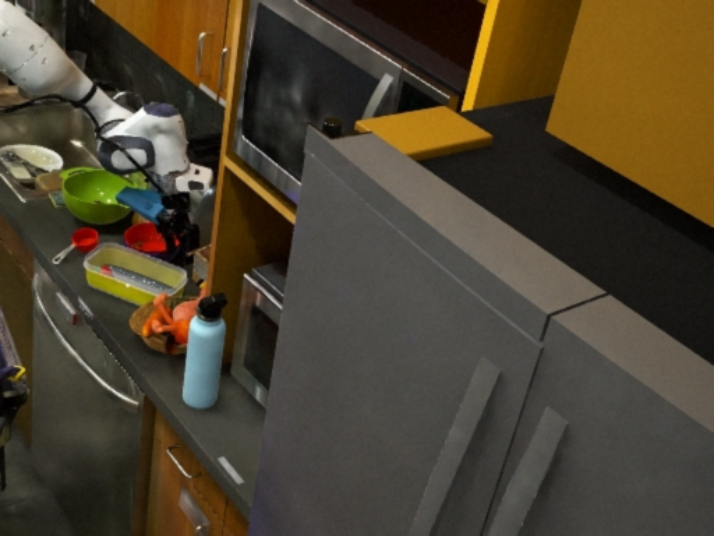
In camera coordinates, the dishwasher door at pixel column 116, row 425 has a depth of 2.4m.
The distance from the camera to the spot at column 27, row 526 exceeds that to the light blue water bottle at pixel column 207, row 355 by 0.8m.
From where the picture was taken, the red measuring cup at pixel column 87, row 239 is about 2.6m away.
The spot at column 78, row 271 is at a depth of 2.5m.
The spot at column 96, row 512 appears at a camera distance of 2.6m.
